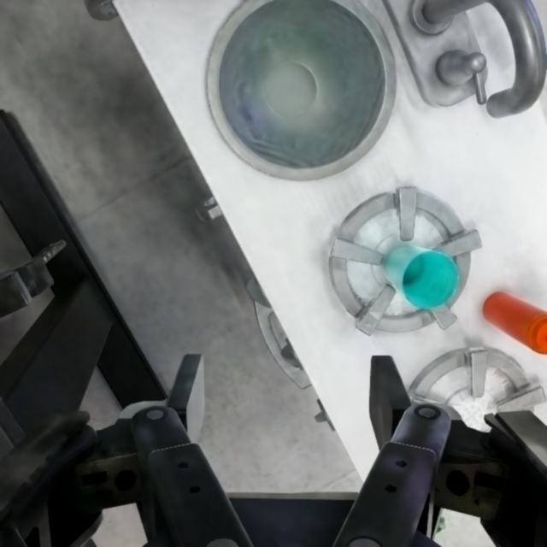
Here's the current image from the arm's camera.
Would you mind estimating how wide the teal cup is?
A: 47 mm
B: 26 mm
A: 47 mm
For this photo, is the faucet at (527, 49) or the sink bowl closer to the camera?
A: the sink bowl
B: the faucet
B: the faucet
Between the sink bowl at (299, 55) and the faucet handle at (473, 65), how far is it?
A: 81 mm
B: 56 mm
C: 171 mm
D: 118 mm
C: 171 mm
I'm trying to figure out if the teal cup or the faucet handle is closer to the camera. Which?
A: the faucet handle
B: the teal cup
A: the faucet handle
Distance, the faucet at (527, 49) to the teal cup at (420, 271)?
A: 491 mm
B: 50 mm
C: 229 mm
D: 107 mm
C: 229 mm
